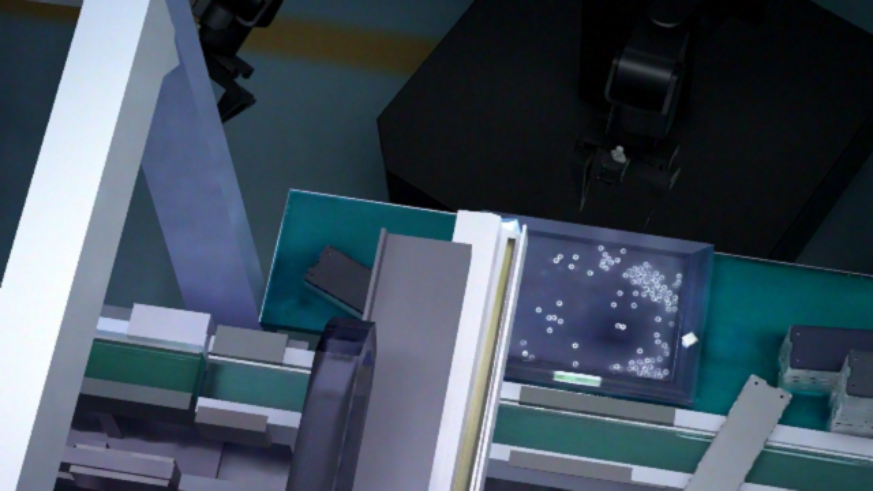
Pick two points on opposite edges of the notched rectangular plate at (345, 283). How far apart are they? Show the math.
Actual size ≈ 5.4 cm
Edges: (332, 297), (354, 259)
Size in the image = sqrt((354 - 332)^2 + (297 - 259)^2) = 44 px
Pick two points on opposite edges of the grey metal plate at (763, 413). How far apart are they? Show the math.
Actual size ≈ 5.2 cm
Edges: (718, 431), (759, 455)
Size in the image = sqrt((759 - 718)^2 + (455 - 431)^2) = 48 px
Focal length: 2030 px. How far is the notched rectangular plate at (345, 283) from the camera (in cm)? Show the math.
Depth = focal length * actual size / size in the image = 2030 * 5.4 / 44 = 249.1 cm
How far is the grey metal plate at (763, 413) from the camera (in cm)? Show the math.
Depth = focal length * actual size / size in the image = 2030 * 5.2 / 48 = 219.9 cm
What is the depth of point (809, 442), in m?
2.24
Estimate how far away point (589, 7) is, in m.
2.82
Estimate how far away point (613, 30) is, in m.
2.84
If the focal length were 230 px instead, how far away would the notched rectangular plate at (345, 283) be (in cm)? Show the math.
Depth = focal length * actual size / size in the image = 230 * 5.4 / 44 = 28.2 cm
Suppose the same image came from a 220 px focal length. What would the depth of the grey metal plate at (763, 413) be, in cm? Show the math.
Depth = focal length * actual size / size in the image = 220 * 5.2 / 48 = 23.8 cm
